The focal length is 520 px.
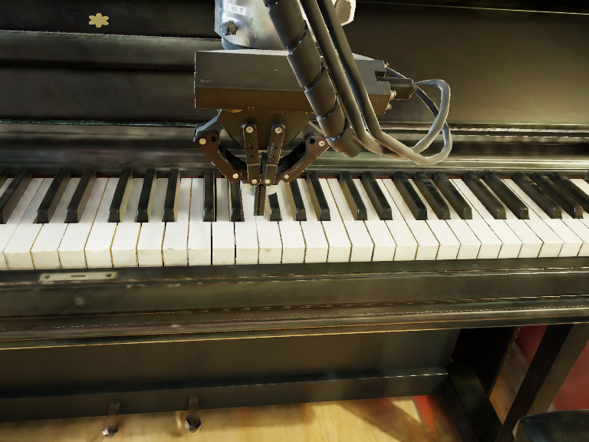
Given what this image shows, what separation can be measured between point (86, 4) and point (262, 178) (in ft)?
0.997

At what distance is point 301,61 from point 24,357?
1107mm

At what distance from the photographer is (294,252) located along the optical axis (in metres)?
0.528

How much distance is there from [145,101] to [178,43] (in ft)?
0.251

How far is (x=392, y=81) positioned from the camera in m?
0.385

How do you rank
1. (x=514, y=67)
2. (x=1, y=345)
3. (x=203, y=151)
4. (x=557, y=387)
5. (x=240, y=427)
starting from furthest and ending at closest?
1. (x=240, y=427)
2. (x=557, y=387)
3. (x=514, y=67)
4. (x=1, y=345)
5. (x=203, y=151)

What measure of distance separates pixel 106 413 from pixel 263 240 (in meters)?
0.865

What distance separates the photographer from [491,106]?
0.647 meters

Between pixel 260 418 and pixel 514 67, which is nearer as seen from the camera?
pixel 514 67

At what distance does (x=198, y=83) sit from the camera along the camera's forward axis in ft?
1.161

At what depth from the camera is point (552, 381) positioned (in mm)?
908

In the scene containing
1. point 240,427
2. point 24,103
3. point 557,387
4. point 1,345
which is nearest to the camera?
point 1,345

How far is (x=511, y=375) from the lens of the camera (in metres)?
1.347

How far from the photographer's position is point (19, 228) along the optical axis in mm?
515

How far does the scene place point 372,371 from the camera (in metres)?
1.249

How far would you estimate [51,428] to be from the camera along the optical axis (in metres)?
1.153

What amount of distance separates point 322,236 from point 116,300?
211 mm

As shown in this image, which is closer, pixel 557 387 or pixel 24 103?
pixel 24 103

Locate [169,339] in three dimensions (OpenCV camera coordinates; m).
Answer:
(-0.128, 0.122, 0.538)

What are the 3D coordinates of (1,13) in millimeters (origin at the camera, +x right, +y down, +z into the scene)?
(-324, -229, 579)

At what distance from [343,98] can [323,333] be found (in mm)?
391

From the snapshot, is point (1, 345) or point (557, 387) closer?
point (1, 345)

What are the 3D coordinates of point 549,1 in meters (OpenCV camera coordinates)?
(0.326, -0.281, 0.670)
